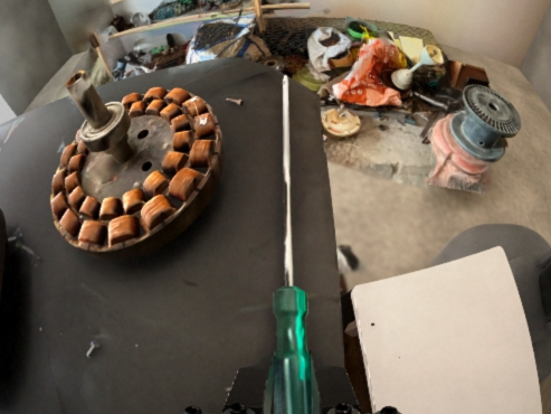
What is the depth value of the long green screwdriver at pixel <288, 302>?
127 millimetres.

Please give distance of point <401, 191> from the orange plastic bag at pixel <352, 90>.
512 millimetres.

What distance separates the orange plastic bag at pixel <352, 90> from the camera?
1128 millimetres.

The large copper stator at pixel <121, 172> is how far from the camera?
165 millimetres.

What's the straight distance from the long green screwdriver at pixel <288, 302> over to the large copper stator at pixel <121, 172>?
137 millimetres.

Tell me the distance from the camera to point <226, 204>.
197 millimetres.

Depth ordering question: point <306, 135> in front of point <363, 96> relative to the camera? Write 1 for yes and 0 for no.
1

which one closer to camera, point <108, 129> or point <401, 191>?
Point <108, 129>.

